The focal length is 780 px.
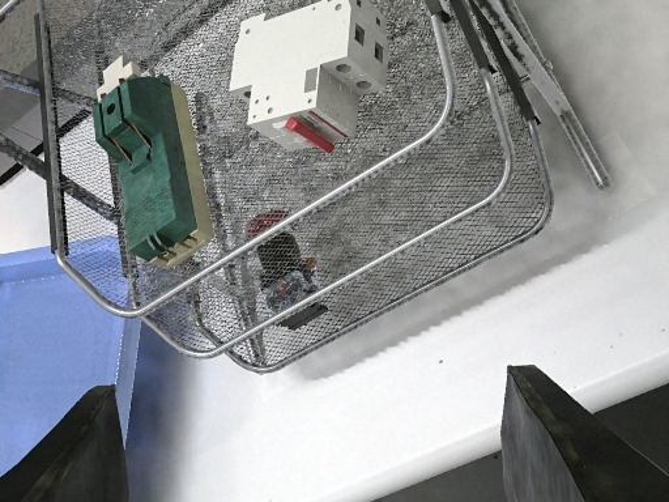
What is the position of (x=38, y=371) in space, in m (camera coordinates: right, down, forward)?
(-0.263, 0.107, 0.689)

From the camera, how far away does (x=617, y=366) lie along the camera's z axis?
0.446m

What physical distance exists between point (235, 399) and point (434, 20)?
14.00 inches

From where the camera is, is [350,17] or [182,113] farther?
[182,113]

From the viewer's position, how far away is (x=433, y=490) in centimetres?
132.9

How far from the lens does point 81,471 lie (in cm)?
10.3

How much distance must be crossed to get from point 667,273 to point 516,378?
1.211 feet

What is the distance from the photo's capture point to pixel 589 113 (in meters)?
0.501

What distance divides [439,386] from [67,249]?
0.251 metres

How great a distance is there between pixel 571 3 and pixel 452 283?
20.9 cm

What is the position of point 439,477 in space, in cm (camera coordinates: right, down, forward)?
(18.0, 38.9, 132.9)

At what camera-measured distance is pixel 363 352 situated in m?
0.548

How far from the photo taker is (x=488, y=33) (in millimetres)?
470

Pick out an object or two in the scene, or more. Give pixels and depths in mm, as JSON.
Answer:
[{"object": "white circuit breaker", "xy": [336, 45], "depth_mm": 375}, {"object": "silver mesh rack", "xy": [494, 21], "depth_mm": 436}]

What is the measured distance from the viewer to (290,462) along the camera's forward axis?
1.826 ft

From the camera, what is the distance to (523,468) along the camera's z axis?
0.111 meters

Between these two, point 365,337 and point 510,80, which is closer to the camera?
point 510,80

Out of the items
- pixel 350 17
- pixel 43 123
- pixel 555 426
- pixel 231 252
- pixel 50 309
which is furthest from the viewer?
pixel 50 309
